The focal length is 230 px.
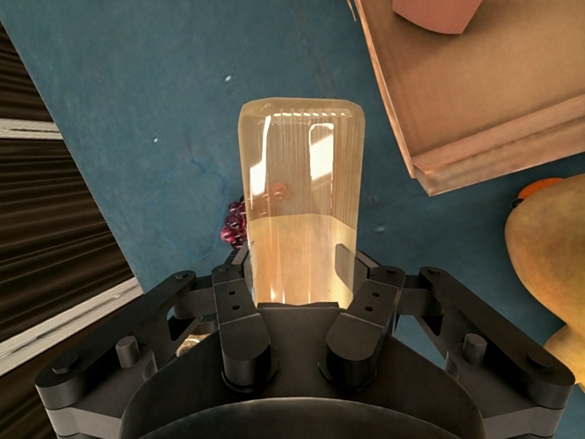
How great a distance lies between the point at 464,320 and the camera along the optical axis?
0.077 metres

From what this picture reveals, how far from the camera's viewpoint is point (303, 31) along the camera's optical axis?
0.199 metres

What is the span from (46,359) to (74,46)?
0.598m

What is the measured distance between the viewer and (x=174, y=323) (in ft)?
0.344

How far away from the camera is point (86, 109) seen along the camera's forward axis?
33.0 centimetres

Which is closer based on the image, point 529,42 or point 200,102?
point 529,42

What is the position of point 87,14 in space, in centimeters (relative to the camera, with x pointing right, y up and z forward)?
(-25.1, 25.1, 28.2)

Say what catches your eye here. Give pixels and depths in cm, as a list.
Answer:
- clear bottle (292, 155): 9.4 cm

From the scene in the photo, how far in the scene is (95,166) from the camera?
14.06 inches

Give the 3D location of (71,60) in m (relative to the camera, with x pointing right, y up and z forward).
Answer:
(-0.302, 0.217, 0.314)

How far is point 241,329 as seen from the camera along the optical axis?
0.063 metres

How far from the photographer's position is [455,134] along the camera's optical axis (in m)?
0.176

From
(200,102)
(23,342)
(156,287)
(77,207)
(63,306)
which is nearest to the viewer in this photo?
(156,287)

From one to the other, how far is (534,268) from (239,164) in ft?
0.827

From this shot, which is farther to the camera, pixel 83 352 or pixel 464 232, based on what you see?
pixel 464 232

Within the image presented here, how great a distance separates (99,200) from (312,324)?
0.448 meters

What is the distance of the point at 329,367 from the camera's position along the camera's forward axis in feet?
0.190

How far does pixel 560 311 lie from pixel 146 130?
41.7cm
